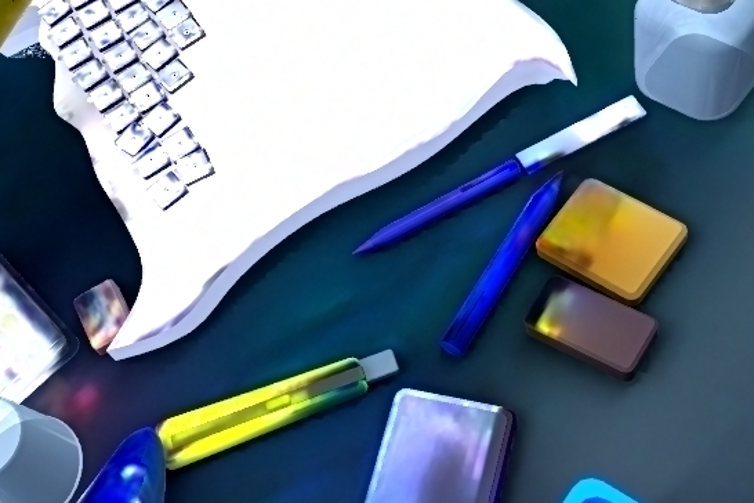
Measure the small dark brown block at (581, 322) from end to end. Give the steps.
Actual size ~ 6.8 cm
Edges: (536, 300), (647, 354)
Apparent size = sqrt((647 - 536)**2 + (354 - 300)**2) = 123 px
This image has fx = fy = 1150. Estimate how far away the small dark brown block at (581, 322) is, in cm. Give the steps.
Depth = focal length * actual size / apparent size = 1150 * 6.8 / 123 = 63.6 cm
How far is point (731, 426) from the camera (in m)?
0.61
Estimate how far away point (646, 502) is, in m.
0.61
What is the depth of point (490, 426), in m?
0.64
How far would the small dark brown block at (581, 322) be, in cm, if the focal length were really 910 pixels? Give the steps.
Depth = focal length * actual size / apparent size = 910 * 6.8 / 123 = 50.3 cm
